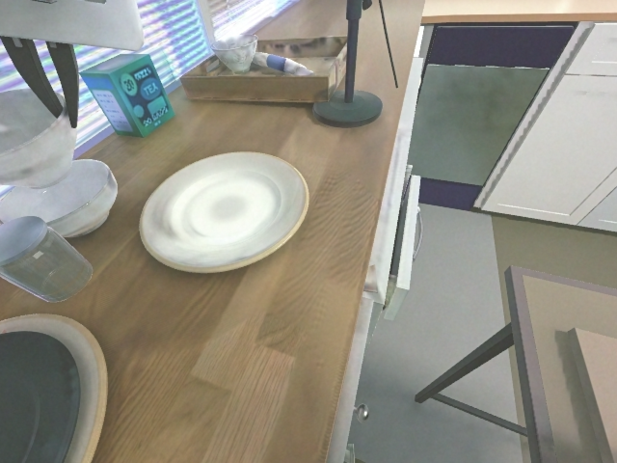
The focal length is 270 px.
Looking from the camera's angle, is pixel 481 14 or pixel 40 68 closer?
pixel 40 68

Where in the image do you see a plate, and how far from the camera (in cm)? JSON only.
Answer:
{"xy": [54, 327], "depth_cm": 29.0}

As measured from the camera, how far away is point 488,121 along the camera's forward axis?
1322 mm

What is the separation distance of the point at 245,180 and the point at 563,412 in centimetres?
55.6

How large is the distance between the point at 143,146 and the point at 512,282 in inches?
30.47

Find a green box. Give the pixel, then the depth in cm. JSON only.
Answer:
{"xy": [132, 98], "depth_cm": 55.0}

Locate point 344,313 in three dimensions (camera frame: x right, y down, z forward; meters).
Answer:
(0.040, 0.095, 0.314)

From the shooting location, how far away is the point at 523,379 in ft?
1.340

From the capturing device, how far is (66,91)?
30.0 cm

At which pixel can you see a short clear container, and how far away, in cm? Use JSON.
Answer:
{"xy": [61, 274], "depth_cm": 31.4}

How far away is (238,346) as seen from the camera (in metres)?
0.294

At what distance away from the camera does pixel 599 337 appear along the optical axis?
1.355 feet

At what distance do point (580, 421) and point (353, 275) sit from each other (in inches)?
13.57

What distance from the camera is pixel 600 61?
1.062 meters

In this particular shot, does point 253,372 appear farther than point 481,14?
No

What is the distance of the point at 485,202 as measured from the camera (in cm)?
163.8

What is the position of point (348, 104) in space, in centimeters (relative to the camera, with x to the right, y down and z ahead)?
(8.5, -27.6, 60.0)

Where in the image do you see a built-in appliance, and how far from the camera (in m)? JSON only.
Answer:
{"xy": [464, 87], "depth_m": 1.248}

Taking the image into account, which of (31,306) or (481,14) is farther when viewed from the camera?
(481,14)

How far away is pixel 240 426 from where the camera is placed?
0.810 ft

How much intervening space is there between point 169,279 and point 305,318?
0.190 metres
